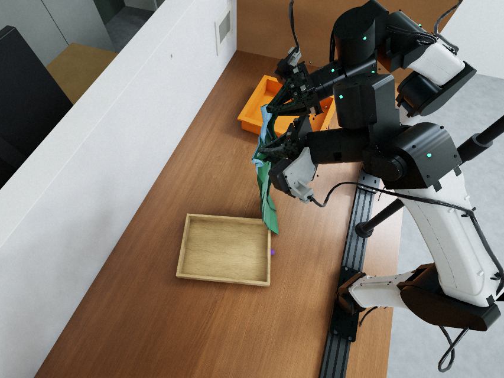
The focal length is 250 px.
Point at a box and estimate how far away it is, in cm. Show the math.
Position in the image: (234, 252)
Edges: (181, 244), (274, 253)
Apparent size = sqrt((274 - 181)**2 + (253 - 244)**2) = 93 px
Real size ~ 30.7 cm
Distance = focal length * real size / apparent size = 250 * 30.7 / 93 = 82.5 cm
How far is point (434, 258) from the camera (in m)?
0.36
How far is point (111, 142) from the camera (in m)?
0.70
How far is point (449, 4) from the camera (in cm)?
90.5
